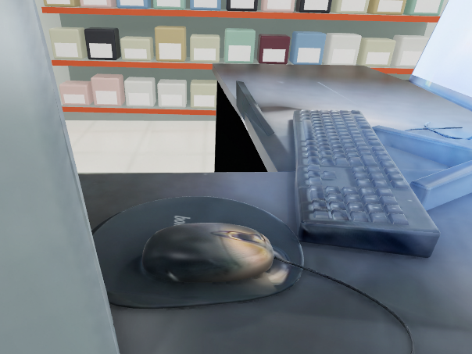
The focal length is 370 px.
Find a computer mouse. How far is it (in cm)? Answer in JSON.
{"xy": [203, 262], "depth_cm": 29.8}
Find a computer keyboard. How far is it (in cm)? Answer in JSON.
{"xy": [359, 190], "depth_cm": 40.8}
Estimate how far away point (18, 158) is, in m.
0.147
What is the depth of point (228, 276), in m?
0.304
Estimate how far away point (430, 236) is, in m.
0.334
